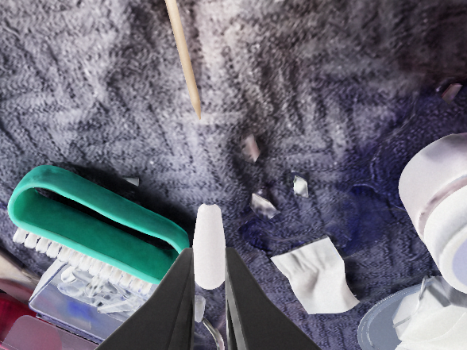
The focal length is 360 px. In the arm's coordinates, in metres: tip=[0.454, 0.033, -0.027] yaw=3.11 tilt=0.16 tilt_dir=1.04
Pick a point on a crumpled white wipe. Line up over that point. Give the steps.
Crumpled white wipe: at (305, 275)
Going straight down, the gripper lands at: (218, 160)
Gap right in the picture ≈ 0.050 m
Gap up in the picture ≈ -0.084 m
Picture right, in the arm's axes = (cos(yaw), sin(yaw)) = (cos(3.11), sin(3.11)) = (-1.000, 0.032)
Picture up, in the arm's axes = (-sin(yaw), cos(yaw)) = (-0.032, -1.000)
Move = gap right × picture right + gap up × picture up = 0.050 × (-1.000, 0.032) + (-0.084) × (-0.032, -1.000) = (-0.047, 0.086) m
Goal = tip + move = (0.454, 0.033) + (-0.047, 0.086) = (0.407, 0.119) m
Distance to move = √((-0.047)² + 0.086²) = 0.098 m
Already lined up (within 0.02 m)? 0.098 ≥ 0.02, so no
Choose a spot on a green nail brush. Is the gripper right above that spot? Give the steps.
Green nail brush: at (56, 179)
Going straight down, the gripper lands at: (218, 160)
Gap right in the picture ≈ -0.076 m
Gap up in the picture ≈ -0.009 m
Picture right, in the arm's axes = (cos(yaw), sin(yaw)) = (cos(3.11), sin(3.11)) = (-1.000, 0.032)
Picture up, in the arm's axes = (-sin(yaw), cos(yaw)) = (-0.032, -1.000)
Move = gap right × picture right + gap up × picture up = -0.076 × (-1.000, 0.032) + (-0.009) × (-0.032, -1.000) = (0.076, 0.007) m
Goal = tip + move = (0.454, 0.033) + (0.076, 0.007) = (0.530, 0.040) m
Distance to move = √(0.076² + 0.007²) = 0.076 m
Lined up (within 0.02 m)? 0.076 ≥ 0.02, so no
